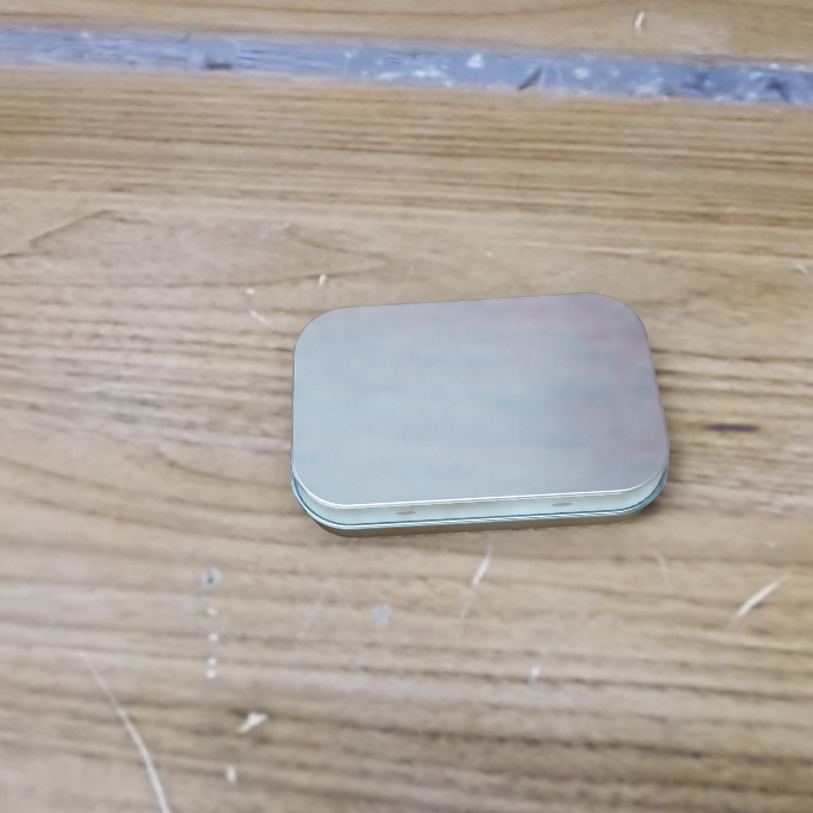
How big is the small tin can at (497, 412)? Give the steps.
Actual span ≈ 9.5 cm
Endpoints: (291, 424), (662, 404)
Span in the image = sqrt((662 - 291)^2 + (424 - 404)^2) = 372 px
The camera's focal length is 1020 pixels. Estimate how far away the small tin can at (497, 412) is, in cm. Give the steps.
Depth = focal length * actual span / span in the image = 1020 * 9.5 / 372 = 26.0 cm
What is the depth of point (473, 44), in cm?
36.9
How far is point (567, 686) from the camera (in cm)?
24.4
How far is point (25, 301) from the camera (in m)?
0.316
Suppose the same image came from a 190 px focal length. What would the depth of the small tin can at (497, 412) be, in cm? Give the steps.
Depth = focal length * actual span / span in the image = 190 * 9.5 / 372 = 4.9 cm
